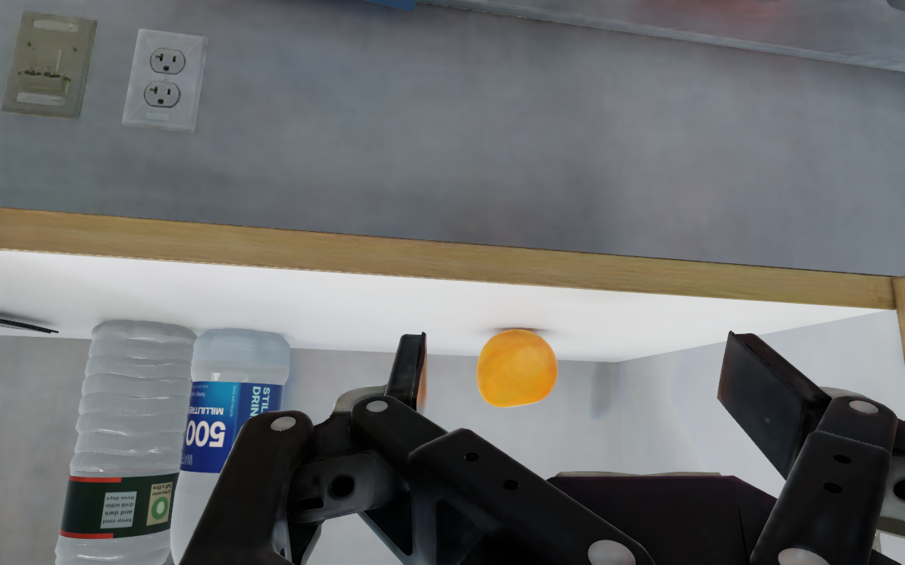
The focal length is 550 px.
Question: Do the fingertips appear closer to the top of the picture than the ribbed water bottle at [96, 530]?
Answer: Yes.

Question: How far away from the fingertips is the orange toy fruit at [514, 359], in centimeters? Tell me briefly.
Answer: Around 18.0 cm to the orange toy fruit at [514, 359].

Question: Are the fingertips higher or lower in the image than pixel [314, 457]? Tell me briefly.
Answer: The fingertips are higher in the image.

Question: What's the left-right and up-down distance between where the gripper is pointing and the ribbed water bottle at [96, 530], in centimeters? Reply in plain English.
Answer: 26.0 cm to the left and 18.5 cm down in the gripper's frame.

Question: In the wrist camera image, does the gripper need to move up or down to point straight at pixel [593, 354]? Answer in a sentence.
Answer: Shift down, then it points at pixel [593, 354].

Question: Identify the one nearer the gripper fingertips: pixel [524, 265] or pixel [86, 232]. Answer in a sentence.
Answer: Closest is pixel [524, 265].

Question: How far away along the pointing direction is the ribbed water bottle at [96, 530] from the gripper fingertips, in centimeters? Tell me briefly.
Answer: 11.5 cm more.

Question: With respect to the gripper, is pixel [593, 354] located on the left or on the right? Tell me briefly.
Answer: Going by the photo, right.

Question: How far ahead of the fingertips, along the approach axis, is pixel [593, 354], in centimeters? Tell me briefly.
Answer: 31.3 cm in the pointing direction.

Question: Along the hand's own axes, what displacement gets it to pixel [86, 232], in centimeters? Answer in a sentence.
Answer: The fingertips will meet pixel [86, 232] after a gripper-frame move of 18.3 cm to the left, 2.2 cm up and 5.6 cm forward.

